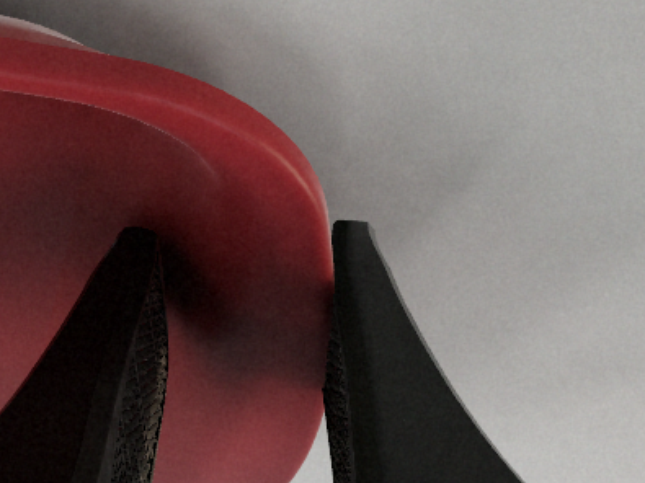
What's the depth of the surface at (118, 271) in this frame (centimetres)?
13.1 centimetres

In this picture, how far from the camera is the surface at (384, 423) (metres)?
0.107 metres

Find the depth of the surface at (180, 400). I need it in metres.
0.174 metres

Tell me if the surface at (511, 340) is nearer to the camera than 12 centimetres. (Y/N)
N

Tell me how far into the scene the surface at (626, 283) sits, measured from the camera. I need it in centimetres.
18.7 centimetres

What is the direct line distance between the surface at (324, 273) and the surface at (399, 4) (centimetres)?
3.3 centimetres

